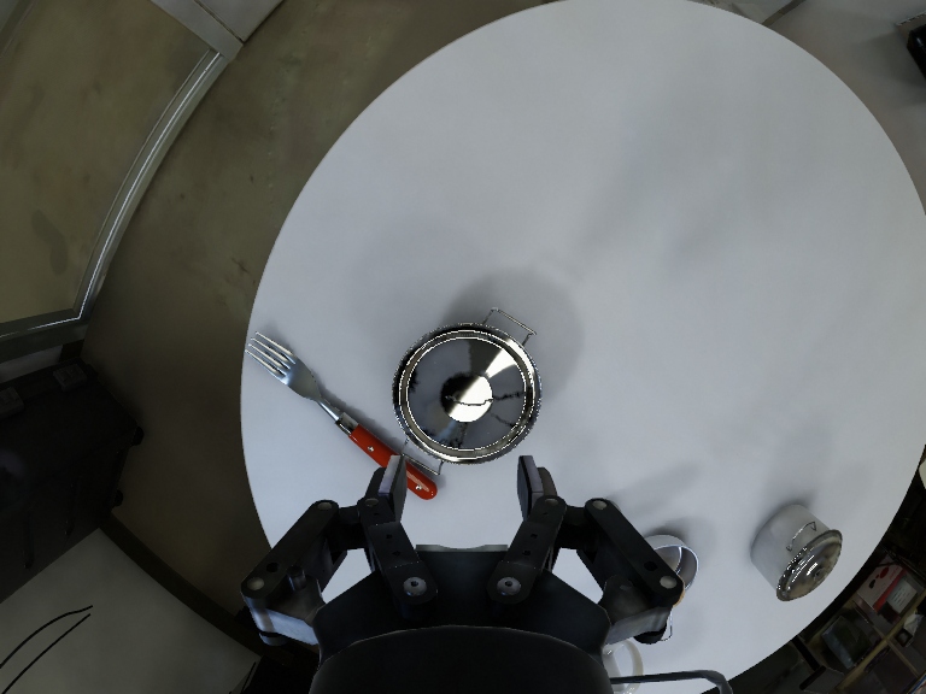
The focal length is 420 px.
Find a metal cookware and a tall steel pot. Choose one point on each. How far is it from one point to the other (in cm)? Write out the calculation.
Metal cookware: pixel (445, 375), depth ≈ 27.4 cm
Tall steel pot: pixel (786, 531), depth ≈ 31.4 cm
Difference in the image plane ≈ 39.3 cm
Depth difference = 31.4 − 27.4 = 4.0 cm
Straight-line distance = √(difference in the image plane² + depth difference²) = √(39.3² + 4.0²) = 39.5 cm
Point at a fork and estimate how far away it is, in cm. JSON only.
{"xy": [358, 434], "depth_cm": 31.3}
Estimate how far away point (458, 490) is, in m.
0.336
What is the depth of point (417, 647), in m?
0.063
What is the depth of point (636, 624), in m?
0.098
